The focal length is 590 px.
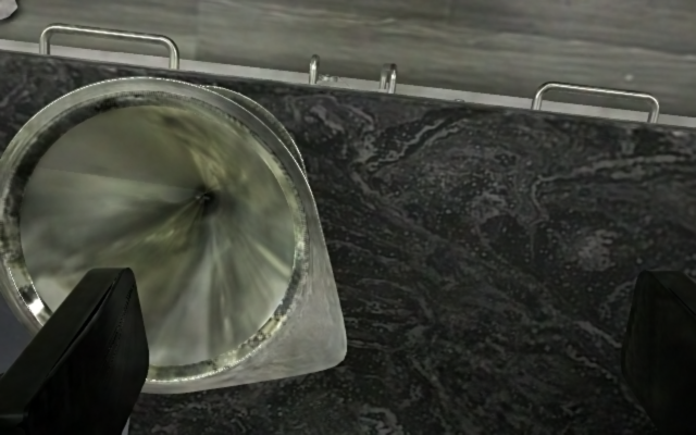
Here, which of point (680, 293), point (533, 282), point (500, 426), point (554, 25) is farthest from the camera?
point (554, 25)

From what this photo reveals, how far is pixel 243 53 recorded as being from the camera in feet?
3.88

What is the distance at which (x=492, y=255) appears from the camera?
383 mm

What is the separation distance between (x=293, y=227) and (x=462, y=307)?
0.22m

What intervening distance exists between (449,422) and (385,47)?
917 millimetres

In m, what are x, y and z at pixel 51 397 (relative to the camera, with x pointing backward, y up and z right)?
(-0.072, -0.022, -0.036)

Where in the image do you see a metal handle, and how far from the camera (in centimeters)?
[655,112], 49.2 centimeters

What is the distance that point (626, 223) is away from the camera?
38.1 centimetres

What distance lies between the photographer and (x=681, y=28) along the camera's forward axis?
1.20 meters

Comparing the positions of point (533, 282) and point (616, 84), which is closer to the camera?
point (533, 282)

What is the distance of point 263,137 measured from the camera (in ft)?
0.61

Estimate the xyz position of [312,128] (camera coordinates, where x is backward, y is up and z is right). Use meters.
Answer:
(-0.358, 0.054, -0.021)

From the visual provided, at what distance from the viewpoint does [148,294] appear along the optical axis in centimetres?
23.1

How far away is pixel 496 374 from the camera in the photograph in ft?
1.33

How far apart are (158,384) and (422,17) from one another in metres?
1.09

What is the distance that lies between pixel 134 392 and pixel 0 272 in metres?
0.12

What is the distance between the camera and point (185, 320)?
0.23m

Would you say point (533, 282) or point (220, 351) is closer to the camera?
point (220, 351)
